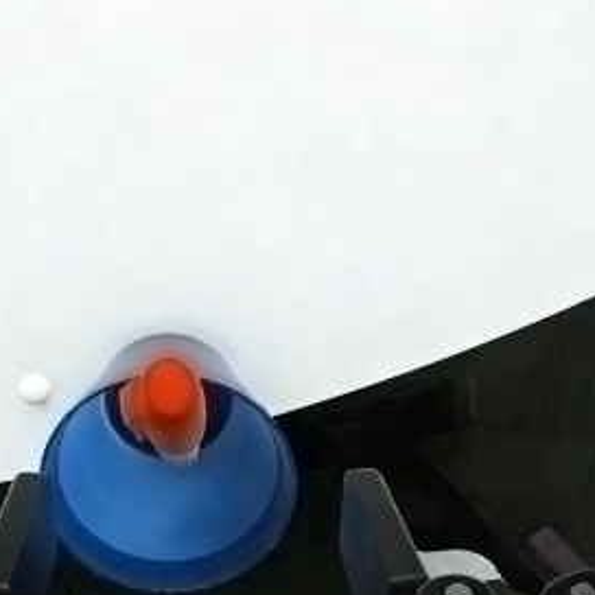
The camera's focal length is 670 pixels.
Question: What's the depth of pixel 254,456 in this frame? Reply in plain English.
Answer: Around 23.7 cm.

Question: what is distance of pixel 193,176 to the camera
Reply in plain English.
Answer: The depth is 25.6 cm.

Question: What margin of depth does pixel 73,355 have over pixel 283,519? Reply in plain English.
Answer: About 6.1 cm.

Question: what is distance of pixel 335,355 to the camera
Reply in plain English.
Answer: Roughly 28.2 cm from the viewpoint.

